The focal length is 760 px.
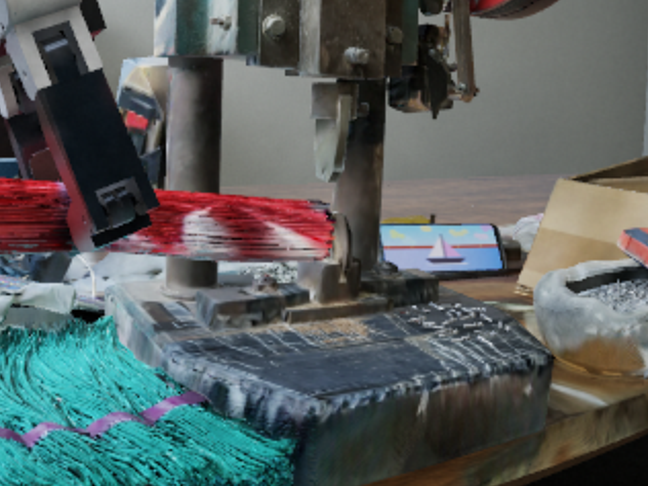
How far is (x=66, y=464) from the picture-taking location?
1.277ft

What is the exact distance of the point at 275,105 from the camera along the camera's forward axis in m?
2.14

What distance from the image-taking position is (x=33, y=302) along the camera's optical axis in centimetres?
56.2

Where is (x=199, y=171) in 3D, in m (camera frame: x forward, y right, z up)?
(0.610, -0.101, 0.058)

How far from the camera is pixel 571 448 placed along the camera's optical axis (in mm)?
575

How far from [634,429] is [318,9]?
0.44m

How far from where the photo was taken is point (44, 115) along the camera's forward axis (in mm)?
351

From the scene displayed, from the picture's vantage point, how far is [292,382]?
462 millimetres

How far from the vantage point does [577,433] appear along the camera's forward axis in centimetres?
57.4

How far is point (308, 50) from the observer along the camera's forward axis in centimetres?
55.2

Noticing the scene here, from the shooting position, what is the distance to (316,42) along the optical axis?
0.54 meters

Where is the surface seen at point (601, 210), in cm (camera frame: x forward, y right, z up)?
(85.8, 32.9, 3.5)

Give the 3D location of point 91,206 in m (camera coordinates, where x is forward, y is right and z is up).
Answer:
(0.348, -0.110, 0.017)
